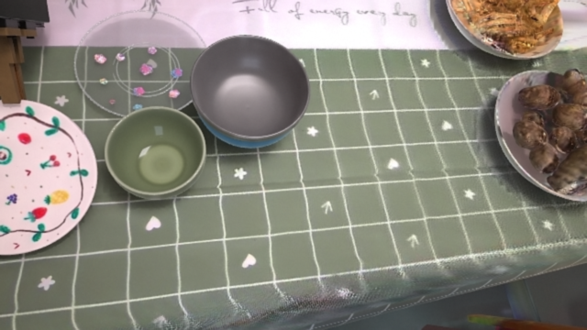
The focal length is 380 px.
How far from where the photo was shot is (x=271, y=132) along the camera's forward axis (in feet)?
1.396

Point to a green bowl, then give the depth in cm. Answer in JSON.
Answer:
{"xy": [167, 168], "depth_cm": 40.7}

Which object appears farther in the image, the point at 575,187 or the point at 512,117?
the point at 512,117

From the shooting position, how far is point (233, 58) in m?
0.433

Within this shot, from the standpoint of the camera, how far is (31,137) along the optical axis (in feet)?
1.196

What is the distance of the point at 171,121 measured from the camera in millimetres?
403

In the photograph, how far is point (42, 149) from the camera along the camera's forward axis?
366 millimetres

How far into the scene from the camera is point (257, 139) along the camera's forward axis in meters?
0.375

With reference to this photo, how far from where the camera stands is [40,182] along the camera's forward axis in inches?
14.31

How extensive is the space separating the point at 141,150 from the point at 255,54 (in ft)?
0.536

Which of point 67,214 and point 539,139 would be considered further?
point 539,139

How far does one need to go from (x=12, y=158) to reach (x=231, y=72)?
9.09 inches

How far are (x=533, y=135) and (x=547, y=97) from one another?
2.79 inches

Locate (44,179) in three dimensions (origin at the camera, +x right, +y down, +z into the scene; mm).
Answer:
(-236, 13, 364)

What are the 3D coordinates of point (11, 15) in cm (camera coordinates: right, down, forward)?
(-23.1, -12.3, 31.5)

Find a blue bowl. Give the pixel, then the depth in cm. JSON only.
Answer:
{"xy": [262, 90], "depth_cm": 44.8}

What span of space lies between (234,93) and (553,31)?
1.502ft

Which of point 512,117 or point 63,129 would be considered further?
point 512,117

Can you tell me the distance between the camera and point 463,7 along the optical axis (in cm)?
55.7
